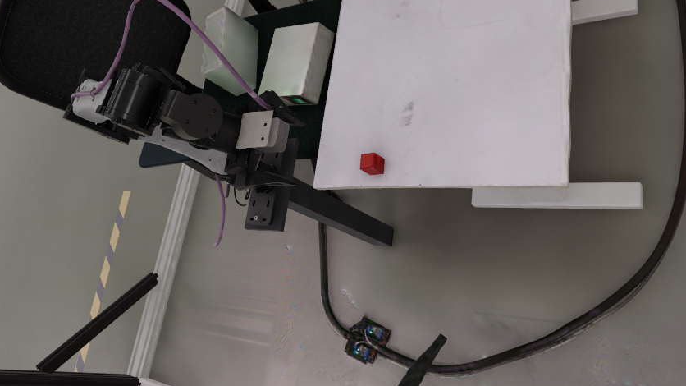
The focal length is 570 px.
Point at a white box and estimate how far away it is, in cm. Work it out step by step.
Pixel: (299, 71)
Edges: (268, 55), (325, 69)
Span in pixels = sqrt((325 - 268)^2 + (69 - 55)^2) = 59 px
Physical span: about 16.0 cm
Distance from the camera = focal length * physical span / span in pixels = 570 * 16.0 / 59 = 154.6 cm
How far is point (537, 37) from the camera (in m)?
1.033
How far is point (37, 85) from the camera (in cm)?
140.3
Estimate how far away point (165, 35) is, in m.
1.704
